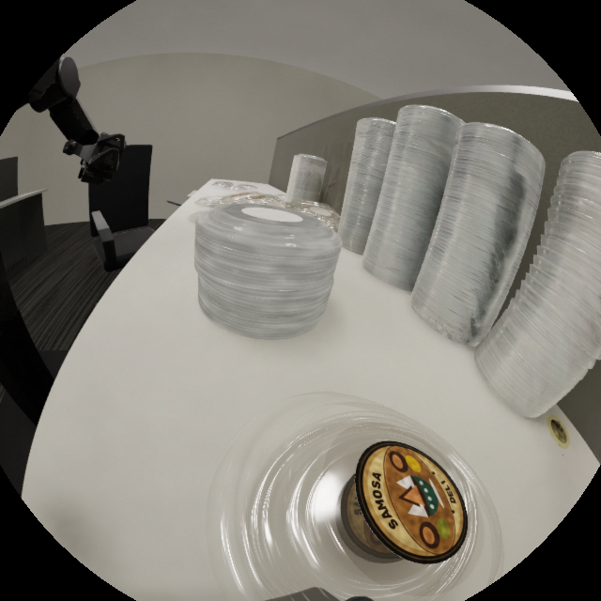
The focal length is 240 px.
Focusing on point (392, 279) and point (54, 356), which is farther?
point (54, 356)

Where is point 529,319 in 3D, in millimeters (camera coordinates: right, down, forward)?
(252, 21, 172)

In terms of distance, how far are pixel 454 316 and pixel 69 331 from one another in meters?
1.728

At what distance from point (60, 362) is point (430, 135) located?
4.150 feet

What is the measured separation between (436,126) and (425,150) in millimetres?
52

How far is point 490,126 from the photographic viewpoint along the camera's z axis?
0.562 feet

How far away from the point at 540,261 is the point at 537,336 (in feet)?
0.282

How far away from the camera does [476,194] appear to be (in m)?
0.220

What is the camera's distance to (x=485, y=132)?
0.182 meters

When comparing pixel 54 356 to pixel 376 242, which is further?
pixel 54 356

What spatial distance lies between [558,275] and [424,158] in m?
0.274

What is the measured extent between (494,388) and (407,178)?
0.342 meters

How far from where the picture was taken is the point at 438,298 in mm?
293

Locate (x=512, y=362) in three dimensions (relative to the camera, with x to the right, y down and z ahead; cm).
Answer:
(24.0, 7.1, 18.5)

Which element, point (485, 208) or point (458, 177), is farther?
point (458, 177)

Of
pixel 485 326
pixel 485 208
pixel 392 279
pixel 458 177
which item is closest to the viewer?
pixel 485 208

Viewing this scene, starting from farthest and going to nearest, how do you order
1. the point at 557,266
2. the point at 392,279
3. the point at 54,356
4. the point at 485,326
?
the point at 54,356, the point at 392,279, the point at 485,326, the point at 557,266

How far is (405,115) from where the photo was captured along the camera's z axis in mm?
301

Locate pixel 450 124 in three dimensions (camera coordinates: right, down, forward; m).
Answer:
(0.249, -0.293, 0.258)

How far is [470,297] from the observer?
25.8 centimetres

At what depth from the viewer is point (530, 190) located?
17.4 centimetres

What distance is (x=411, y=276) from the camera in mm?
393

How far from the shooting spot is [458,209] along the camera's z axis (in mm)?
249
